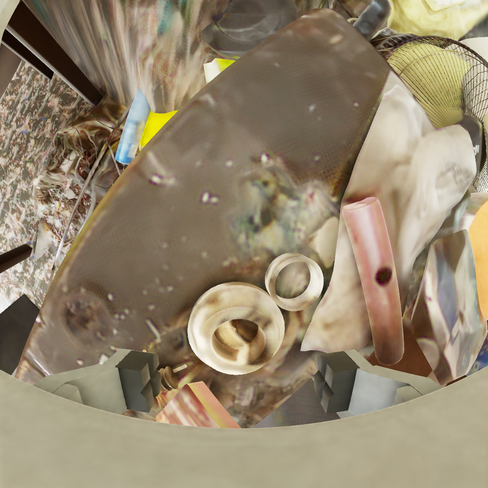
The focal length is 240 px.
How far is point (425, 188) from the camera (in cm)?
11.4
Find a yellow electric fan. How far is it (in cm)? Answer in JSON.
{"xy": [442, 80], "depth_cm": 23.7}
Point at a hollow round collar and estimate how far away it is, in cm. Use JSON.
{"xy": [227, 336], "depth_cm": 12.3}
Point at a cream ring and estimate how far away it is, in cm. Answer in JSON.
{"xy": [315, 281], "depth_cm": 12.3}
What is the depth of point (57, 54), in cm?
22.8
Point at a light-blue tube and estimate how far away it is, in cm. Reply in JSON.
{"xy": [131, 139], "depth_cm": 40.0}
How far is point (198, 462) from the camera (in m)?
0.024
